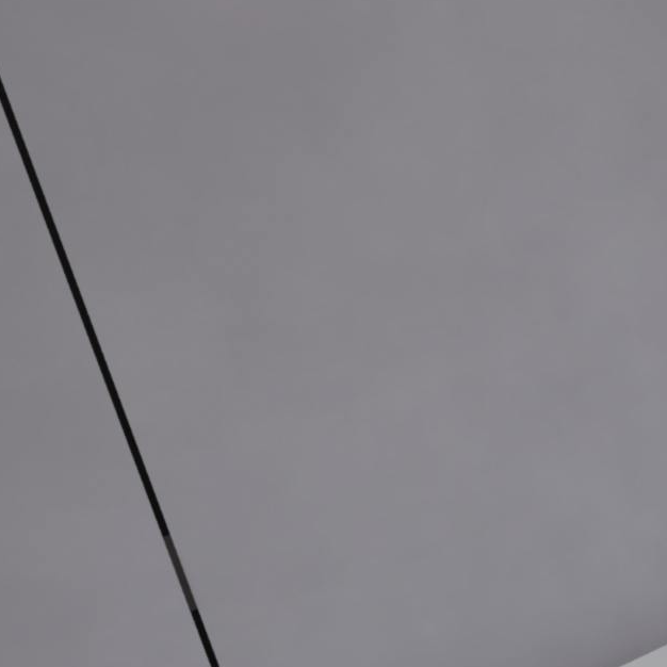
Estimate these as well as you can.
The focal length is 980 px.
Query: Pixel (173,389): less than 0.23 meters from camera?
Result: No
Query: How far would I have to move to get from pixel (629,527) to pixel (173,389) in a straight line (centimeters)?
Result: It comes to 25.4 centimeters.
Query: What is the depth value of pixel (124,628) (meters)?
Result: The camera is 0.464 meters from pixel (124,628).
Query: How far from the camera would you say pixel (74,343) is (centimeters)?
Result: Its depth is about 46.0 centimeters.
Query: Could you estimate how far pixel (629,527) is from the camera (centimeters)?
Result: About 52.5 centimeters.
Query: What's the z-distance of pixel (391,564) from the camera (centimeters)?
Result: Depth: 49.5 centimeters.
